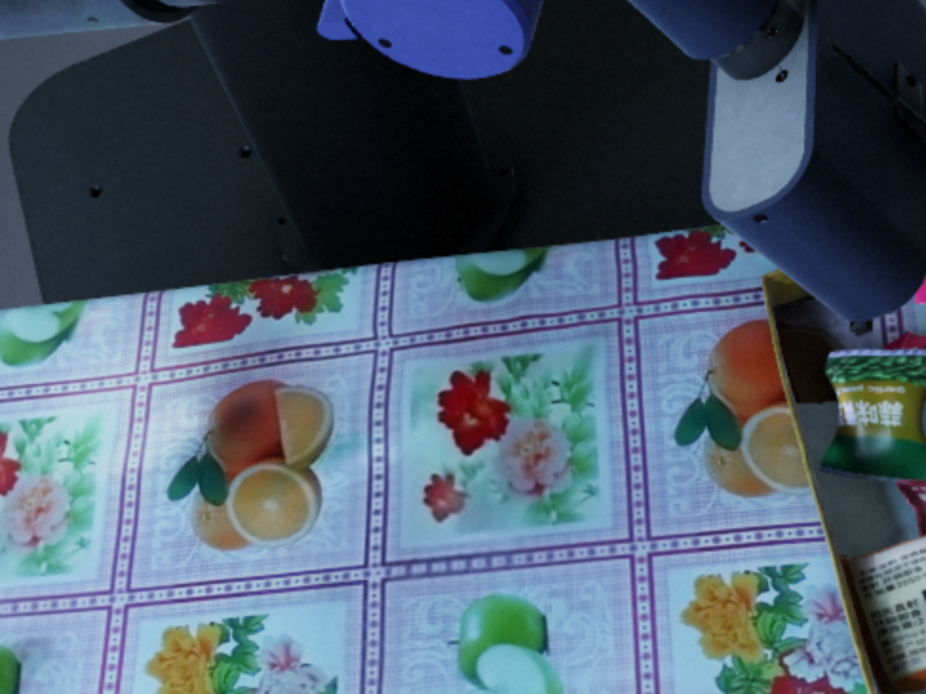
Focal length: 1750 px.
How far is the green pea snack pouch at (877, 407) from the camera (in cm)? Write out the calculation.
Physical span ~ 6.1 cm
Edge pixels: (875, 480), (879, 350)
Apparent span = sqrt((879 - 875)**2 + (480 - 350)**2) = 130 px
Distance = focal length * physical span / apparent span = 1750 * 6.1 / 130 = 82.1 cm
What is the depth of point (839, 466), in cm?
80.0
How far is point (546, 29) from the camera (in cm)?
144.9
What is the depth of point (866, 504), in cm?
79.2
